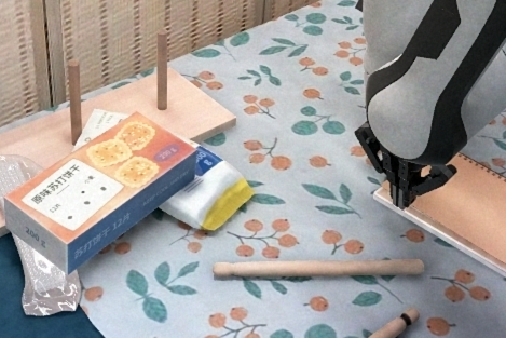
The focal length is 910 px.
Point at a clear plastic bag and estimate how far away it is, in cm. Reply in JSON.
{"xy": [41, 275], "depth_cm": 94.5}
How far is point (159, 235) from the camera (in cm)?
104.1
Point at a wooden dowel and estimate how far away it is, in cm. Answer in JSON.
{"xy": [244, 269], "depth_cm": 98.9}
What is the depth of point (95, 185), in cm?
98.3
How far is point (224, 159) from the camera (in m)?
1.163
